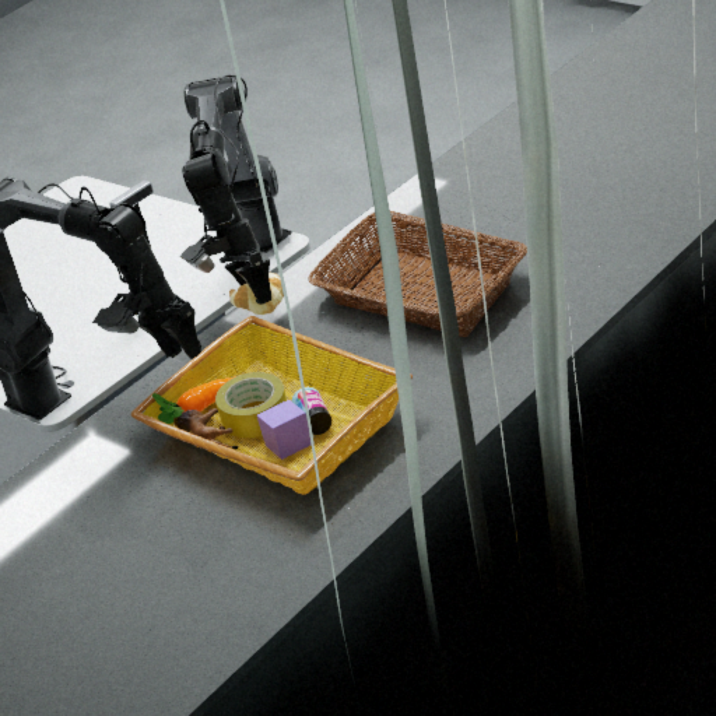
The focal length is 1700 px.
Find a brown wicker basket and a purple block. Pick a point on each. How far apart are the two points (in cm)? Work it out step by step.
Brown wicker basket: pixel (374, 301), depth ≈ 278.7 cm
Purple block: pixel (277, 425), depth ≈ 254.5 cm
Offset in the image plane ≈ 24.3 cm
Depth offset = 278.7 - 254.5 = 24.2 cm
Total distance = sqrt(offset in the image plane^2 + depth offset^2) = sqrt(24.3^2 + 24.2^2) = 34.3 cm
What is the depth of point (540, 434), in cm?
262.6
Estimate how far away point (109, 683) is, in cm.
226.2
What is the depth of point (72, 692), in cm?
225.8
